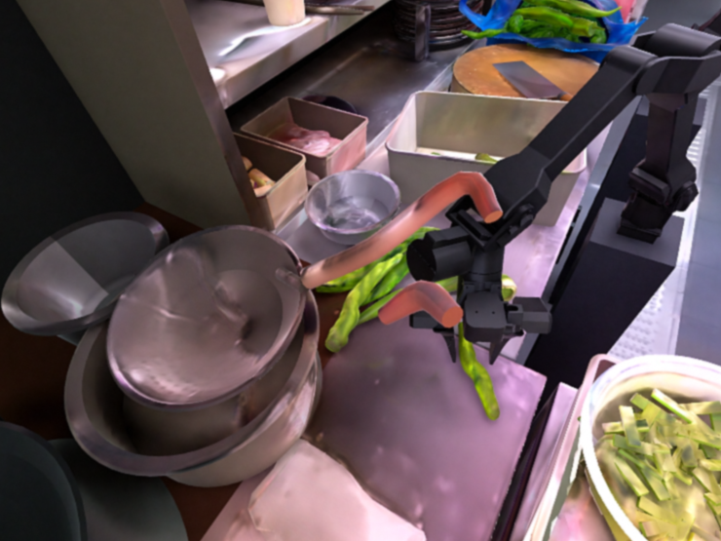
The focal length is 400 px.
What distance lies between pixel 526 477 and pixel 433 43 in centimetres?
123.1

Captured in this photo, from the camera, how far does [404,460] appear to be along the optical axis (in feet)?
1.757

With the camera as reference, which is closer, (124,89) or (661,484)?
(661,484)

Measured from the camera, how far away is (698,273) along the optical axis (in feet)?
5.503

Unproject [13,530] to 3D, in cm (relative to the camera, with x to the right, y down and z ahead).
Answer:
(-36.1, 27.0, 41.3)

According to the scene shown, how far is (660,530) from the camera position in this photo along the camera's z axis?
346mm

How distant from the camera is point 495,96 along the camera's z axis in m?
0.852

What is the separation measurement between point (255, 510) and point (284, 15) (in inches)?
29.70

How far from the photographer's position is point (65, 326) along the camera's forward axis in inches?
21.08

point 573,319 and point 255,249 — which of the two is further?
point 573,319

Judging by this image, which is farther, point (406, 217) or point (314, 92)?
point (314, 92)

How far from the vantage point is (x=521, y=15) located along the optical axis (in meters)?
1.107

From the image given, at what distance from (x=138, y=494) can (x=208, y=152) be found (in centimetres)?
48.9

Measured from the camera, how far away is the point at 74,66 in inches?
26.76

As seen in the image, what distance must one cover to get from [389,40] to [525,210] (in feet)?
3.884

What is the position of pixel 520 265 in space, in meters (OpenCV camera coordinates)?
(0.292, -0.009, 0.732)

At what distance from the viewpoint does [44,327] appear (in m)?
0.538
